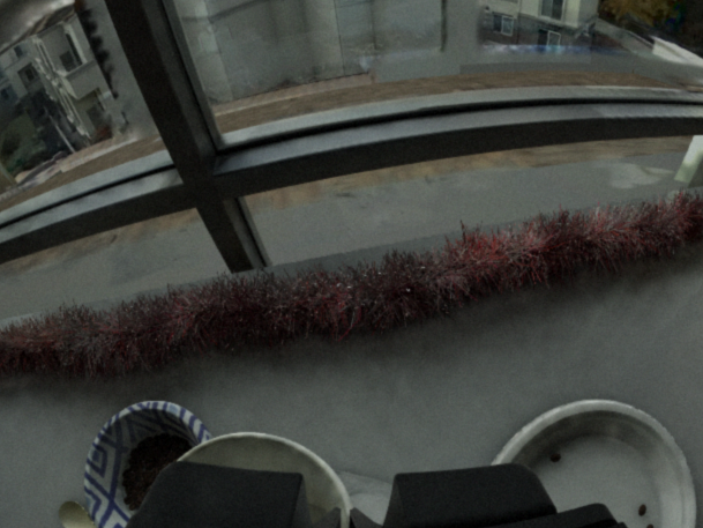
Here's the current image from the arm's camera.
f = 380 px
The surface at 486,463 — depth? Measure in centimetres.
27.7cm

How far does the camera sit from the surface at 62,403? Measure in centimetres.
34.1cm

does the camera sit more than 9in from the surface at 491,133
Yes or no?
yes

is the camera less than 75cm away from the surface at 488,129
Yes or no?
yes

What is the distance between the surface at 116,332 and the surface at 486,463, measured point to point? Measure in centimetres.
38.0cm

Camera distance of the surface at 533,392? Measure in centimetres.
31.0cm

